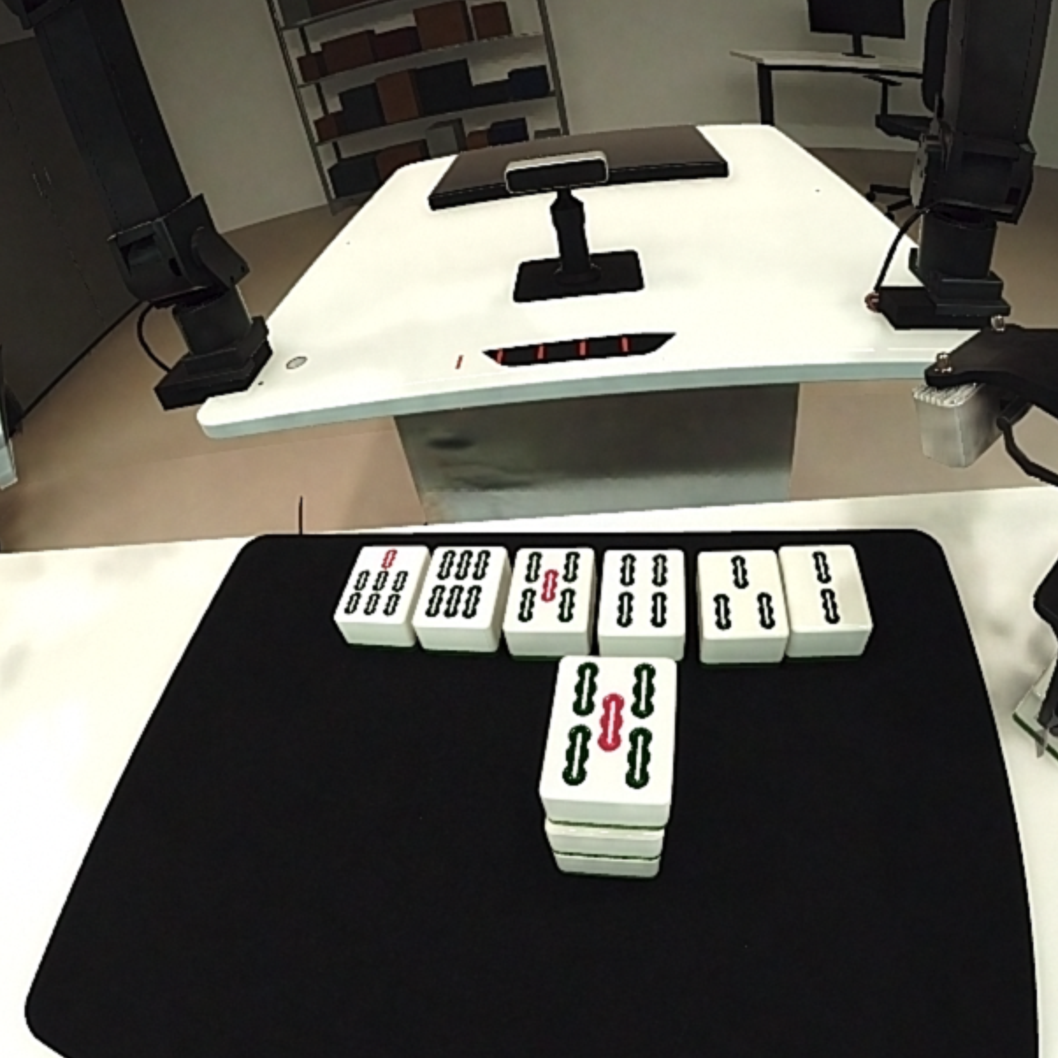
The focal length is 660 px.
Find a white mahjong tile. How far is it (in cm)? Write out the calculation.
Position in the image: (557, 586)
Opposite edges: (550, 548), (550, 660)
Apparent span = 660 - 548 = 112 px
Real span ~ 4.7 cm
Distance = focal length * real span / apparent span = 660 * 4.7 / 112 = 27.7 cm
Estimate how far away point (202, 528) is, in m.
1.679
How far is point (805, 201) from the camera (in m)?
0.598
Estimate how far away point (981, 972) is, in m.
0.129
